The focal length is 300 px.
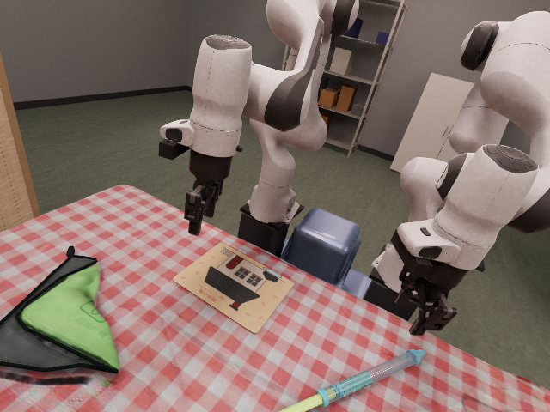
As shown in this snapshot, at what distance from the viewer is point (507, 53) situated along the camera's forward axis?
1.781 ft

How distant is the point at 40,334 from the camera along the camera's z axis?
0.575 m

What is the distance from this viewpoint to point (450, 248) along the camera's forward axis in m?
0.451

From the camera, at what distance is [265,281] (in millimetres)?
832

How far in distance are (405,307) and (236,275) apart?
0.513m

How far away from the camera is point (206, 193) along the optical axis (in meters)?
0.549

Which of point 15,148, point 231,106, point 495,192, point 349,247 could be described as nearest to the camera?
point 495,192

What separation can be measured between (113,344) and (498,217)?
0.700 meters

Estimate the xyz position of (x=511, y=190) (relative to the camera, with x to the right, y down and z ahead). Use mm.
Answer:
(312, -21, 397)

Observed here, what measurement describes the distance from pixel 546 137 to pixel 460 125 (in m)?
0.261

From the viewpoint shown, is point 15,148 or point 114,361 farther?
point 15,148

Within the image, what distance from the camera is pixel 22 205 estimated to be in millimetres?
1199

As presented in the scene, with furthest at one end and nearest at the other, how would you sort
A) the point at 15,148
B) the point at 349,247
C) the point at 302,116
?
the point at 15,148 > the point at 349,247 > the point at 302,116

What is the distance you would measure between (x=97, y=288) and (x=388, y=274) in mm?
782

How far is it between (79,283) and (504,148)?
85.6 cm

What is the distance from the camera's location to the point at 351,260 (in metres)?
1.100

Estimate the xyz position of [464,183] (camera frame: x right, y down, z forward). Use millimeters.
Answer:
(273, -33, 433)

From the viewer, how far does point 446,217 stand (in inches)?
18.22

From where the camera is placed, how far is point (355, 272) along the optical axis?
149.2cm

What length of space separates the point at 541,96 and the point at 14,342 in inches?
41.00

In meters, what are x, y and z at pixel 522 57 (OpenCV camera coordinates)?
(0.432, -0.260, 0.525)

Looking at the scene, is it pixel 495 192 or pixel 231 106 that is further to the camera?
pixel 231 106

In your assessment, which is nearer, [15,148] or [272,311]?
[272,311]
